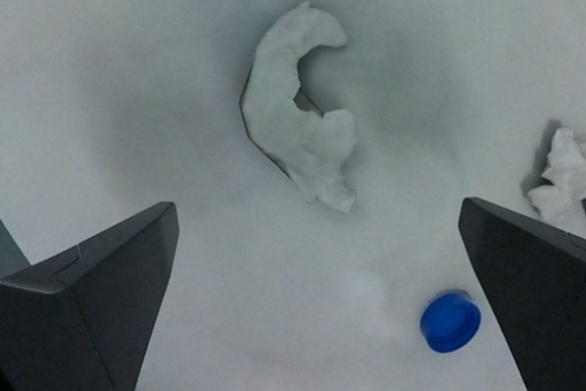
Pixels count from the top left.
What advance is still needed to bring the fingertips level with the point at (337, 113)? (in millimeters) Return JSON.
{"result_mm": 65}

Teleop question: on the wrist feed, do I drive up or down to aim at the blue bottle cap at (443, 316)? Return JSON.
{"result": "down"}

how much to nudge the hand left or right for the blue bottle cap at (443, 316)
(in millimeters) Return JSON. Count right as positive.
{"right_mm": 89}

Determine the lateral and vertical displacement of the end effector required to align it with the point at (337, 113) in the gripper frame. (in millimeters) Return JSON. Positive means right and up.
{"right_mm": 12, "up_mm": 13}

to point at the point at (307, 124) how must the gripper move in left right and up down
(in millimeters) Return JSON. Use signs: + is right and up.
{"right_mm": -1, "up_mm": 10}

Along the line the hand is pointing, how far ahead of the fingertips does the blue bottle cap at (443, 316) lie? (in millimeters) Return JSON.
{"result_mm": 78}

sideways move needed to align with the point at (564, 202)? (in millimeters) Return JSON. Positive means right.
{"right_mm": 164}

